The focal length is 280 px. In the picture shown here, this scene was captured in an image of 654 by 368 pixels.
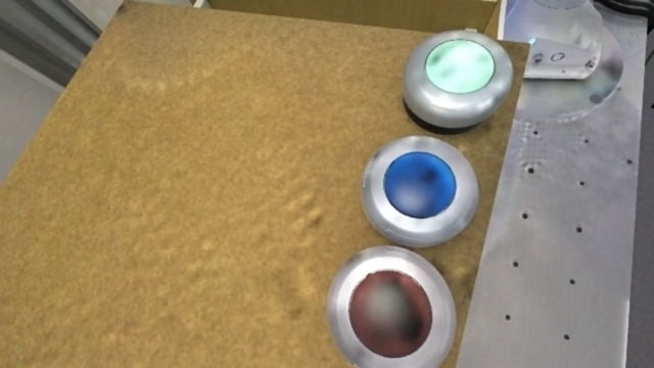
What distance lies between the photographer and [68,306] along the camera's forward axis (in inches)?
8.99

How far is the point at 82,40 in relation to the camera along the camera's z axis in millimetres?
324

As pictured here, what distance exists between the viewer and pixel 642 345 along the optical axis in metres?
1.116

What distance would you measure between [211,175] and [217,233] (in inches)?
2.03

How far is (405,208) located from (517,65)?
0.163 metres

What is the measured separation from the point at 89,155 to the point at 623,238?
84.4cm

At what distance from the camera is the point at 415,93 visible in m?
0.197

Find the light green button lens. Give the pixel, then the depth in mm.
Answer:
(449, 74), 191 mm

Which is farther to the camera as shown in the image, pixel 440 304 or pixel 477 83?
pixel 477 83

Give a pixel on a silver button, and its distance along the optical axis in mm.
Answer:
(390, 226), 171 mm

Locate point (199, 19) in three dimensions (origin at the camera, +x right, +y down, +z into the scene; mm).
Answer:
(-137, -176, 305)

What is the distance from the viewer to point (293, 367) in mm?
188

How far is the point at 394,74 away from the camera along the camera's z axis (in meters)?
0.244

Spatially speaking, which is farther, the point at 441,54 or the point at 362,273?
the point at 441,54

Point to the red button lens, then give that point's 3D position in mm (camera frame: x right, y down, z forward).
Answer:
[377, 307], at (28, 67, 155)

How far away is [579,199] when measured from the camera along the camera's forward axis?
569mm

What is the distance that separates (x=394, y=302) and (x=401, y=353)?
25 mm

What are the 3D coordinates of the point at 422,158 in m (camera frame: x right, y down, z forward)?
(0.060, -0.016, 0.177)

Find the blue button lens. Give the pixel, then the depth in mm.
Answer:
(414, 192), 171 mm

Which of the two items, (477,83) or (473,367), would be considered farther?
(473,367)

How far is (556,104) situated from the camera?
62.0 cm
